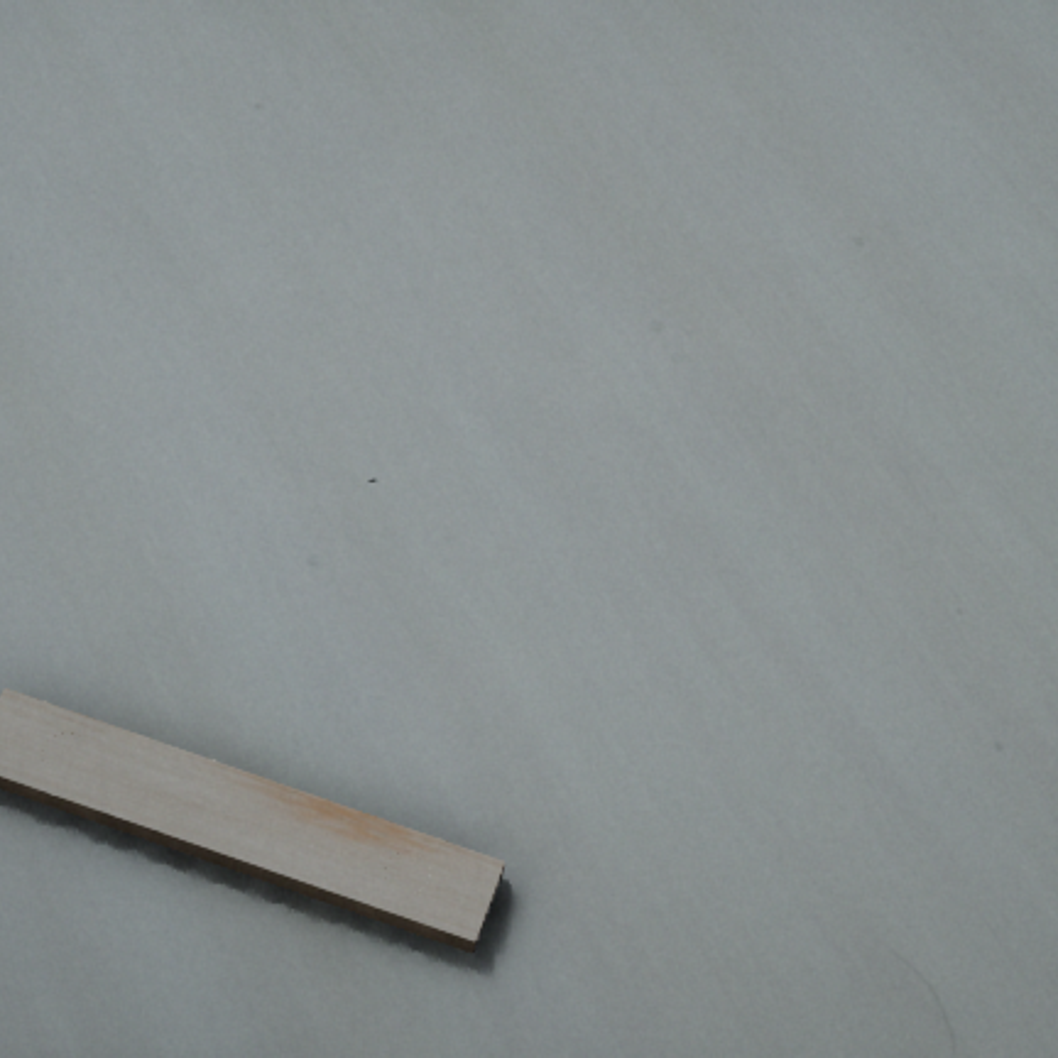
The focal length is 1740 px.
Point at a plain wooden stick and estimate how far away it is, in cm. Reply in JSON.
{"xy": [351, 863], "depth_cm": 34.0}
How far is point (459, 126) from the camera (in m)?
0.46
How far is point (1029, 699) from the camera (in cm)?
39.3
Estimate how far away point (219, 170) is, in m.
0.44
